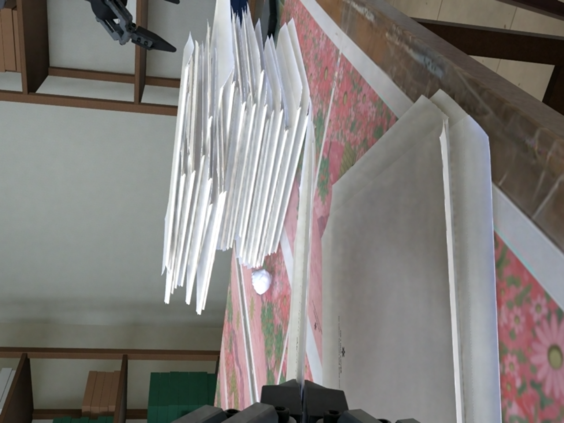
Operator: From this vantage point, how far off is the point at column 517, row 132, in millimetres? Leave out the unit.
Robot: 207
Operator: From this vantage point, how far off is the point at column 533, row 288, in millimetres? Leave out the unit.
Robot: 193
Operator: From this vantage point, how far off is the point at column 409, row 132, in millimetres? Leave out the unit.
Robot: 289
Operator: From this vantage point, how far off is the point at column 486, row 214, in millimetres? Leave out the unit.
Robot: 221
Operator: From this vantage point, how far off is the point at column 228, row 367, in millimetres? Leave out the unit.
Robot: 1087
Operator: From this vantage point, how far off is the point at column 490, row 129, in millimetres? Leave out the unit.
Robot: 225
